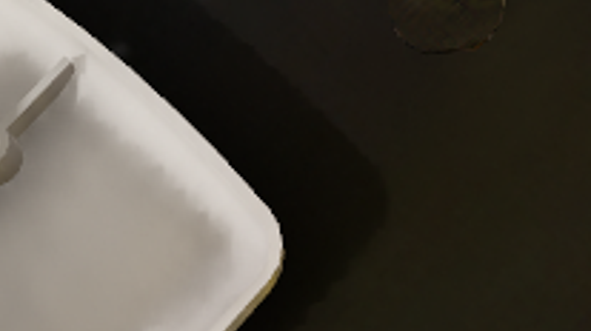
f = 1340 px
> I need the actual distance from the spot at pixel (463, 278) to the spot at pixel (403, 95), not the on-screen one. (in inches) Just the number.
1.0
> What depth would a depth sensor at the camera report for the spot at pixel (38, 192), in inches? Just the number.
6.4
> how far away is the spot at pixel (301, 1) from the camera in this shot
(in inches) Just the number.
6.8
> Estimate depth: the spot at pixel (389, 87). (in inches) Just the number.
6.6
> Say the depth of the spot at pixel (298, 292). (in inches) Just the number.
6.3
